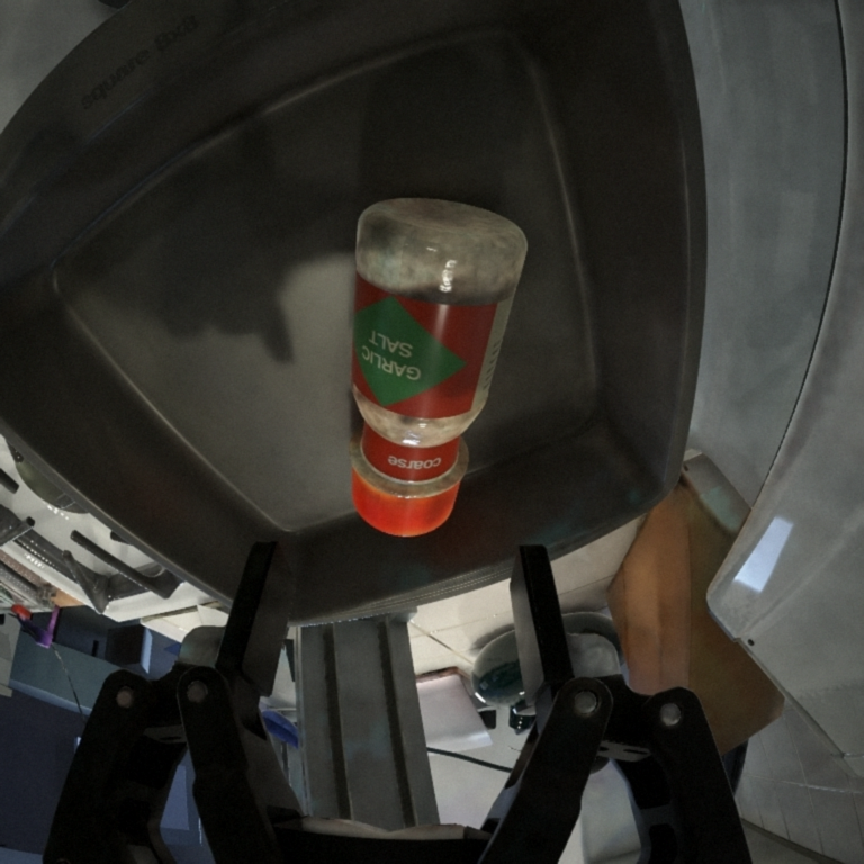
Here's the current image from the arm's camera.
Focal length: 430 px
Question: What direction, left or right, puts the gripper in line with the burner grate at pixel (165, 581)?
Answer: left

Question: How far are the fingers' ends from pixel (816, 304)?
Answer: 181 millimeters

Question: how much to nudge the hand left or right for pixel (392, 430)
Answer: 3 millimeters left

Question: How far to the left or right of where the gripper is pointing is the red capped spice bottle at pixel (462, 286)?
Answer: 16 millimeters right

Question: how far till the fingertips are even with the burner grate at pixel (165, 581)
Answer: 71 millimeters

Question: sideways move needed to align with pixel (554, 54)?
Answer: 43 millimeters right

